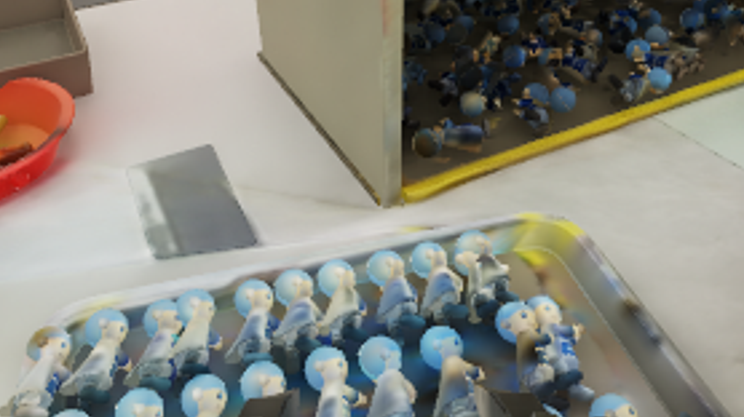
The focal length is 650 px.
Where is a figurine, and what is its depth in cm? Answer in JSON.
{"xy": [563, 362], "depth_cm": 35.4}
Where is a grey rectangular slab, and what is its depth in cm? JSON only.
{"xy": [188, 180], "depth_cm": 54.0}
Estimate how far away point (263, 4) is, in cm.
65.7
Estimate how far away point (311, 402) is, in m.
0.365
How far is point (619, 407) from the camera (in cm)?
33.0
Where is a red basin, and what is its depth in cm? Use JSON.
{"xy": [1, 153], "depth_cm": 55.2}
